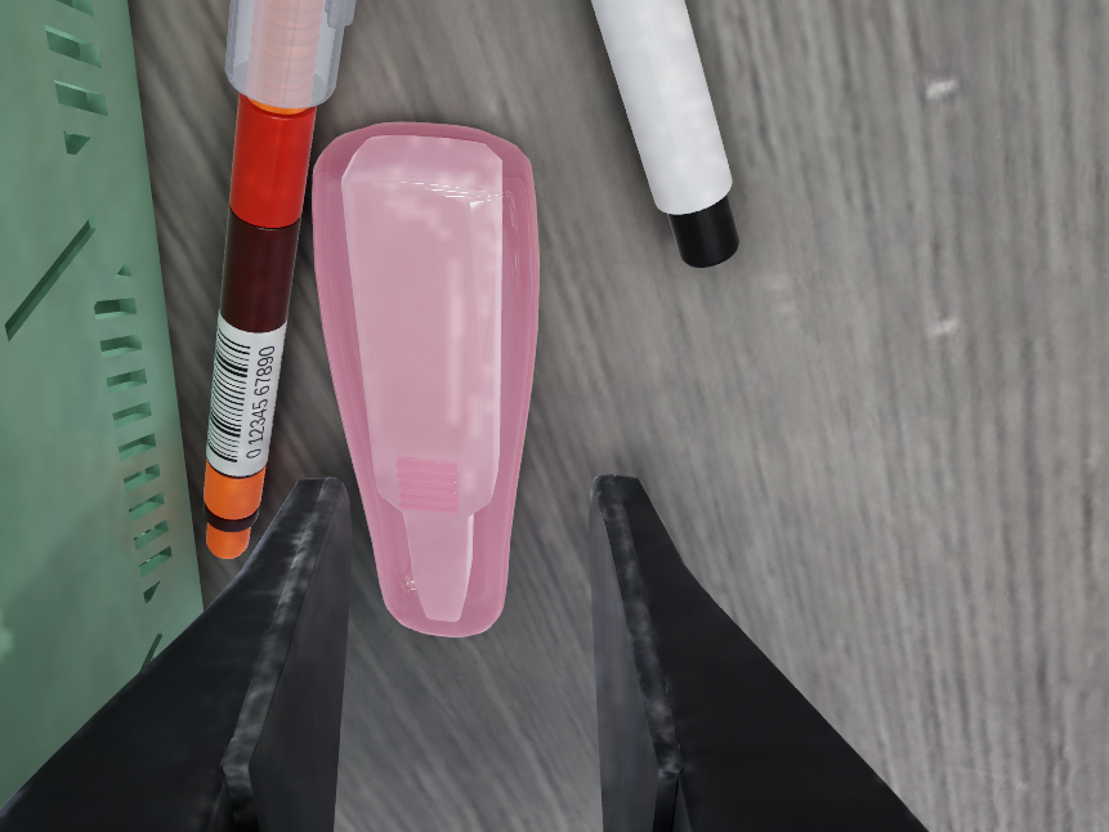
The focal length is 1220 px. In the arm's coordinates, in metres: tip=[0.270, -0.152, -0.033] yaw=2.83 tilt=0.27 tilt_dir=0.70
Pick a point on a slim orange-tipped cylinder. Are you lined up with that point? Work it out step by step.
Slim orange-tipped cylinder: pixel (258, 330)
Where the gripper would land: (480, 531)
Offset right in the picture ≈ -0.032 m
Offset up in the picture ≈ 0.031 m
Picture right, in the arm's axes = (cos(yaw), sin(yaw)) = (cos(2.83), sin(2.83)) = (-0.952, 0.307)
Picture up, in the arm's axes = (-sin(yaw), cos(yaw)) = (-0.307, -0.952)
Move = offset right · picture right + offset up · picture up = -0.032 · (-0.952, 0.307) + 0.031 · (-0.307, -0.952) = (0.021, -0.039) m
Goal = tip + move = (0.270, -0.152) + (0.021, -0.039) = (0.291, -0.191) m
Length of the move = √(0.021² + (-0.039)²) = 0.044 m
Lined up (within 0.02 m)? 0.044 ≥ 0.02, so no
